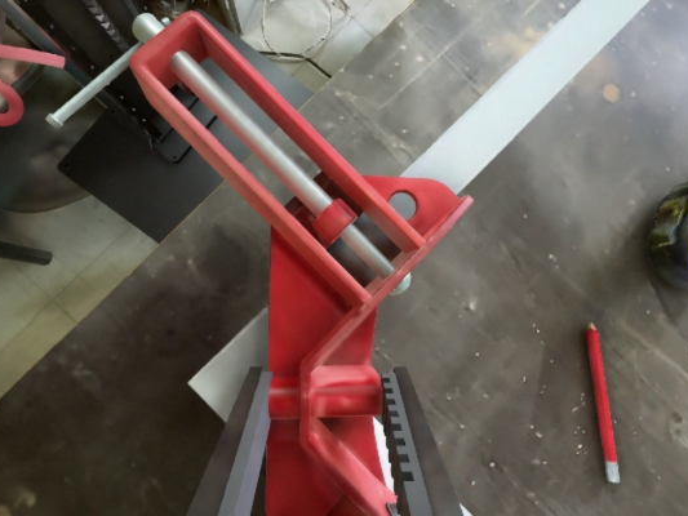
The distance between the lens and the surface at (594,18) is 0.13 metres.
The surface at (52,210) sits 1.05 metres from the camera.
The nearer to the camera, of the red pencil at (599,378) and the red corner clamp at (332,471), is the red corner clamp.
The Euclidean distance from the red corner clamp at (332,471) to the red pencil at (599,378) measures 0.24 metres.
